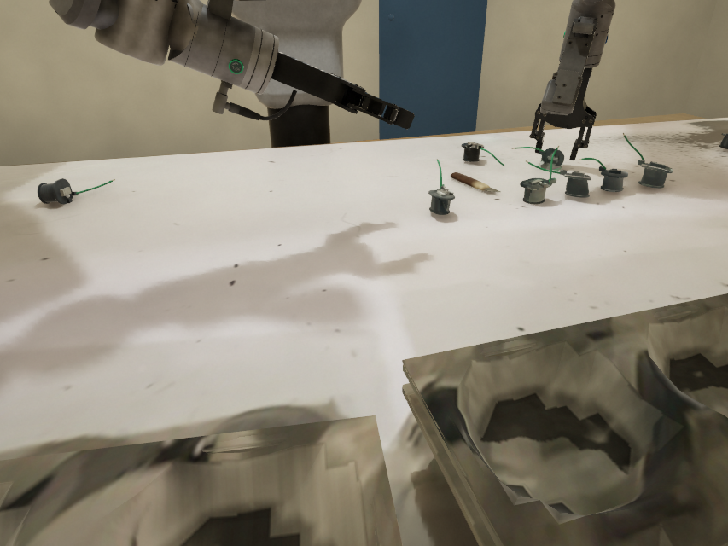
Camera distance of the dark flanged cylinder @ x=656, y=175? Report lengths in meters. About 0.698m.
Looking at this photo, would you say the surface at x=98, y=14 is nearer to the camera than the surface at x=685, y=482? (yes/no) No.
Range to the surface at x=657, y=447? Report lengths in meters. About 0.237m.
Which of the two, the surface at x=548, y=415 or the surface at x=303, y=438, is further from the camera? The surface at x=548, y=415.
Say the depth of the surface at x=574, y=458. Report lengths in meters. About 0.249m.
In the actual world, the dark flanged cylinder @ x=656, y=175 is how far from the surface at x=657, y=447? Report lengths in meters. About 0.588m.
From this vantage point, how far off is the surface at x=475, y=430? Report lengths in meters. About 0.260m.
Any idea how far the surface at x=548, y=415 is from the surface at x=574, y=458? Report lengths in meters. About 0.031m.
